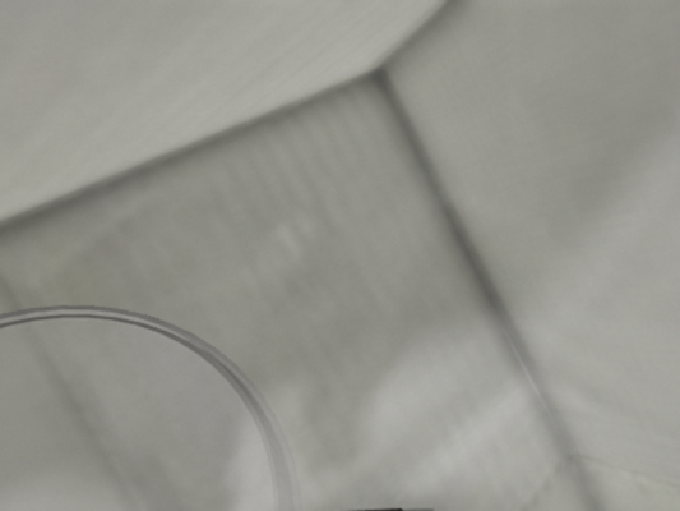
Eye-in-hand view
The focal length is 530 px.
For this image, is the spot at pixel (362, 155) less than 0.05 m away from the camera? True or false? false
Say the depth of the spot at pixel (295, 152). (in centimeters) 11.4 cm
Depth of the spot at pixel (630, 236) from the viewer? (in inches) 3.8 in
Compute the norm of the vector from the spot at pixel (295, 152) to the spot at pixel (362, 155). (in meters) 0.017 m
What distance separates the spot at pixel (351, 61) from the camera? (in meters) 0.106 m
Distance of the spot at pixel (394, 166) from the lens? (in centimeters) 12.5 cm
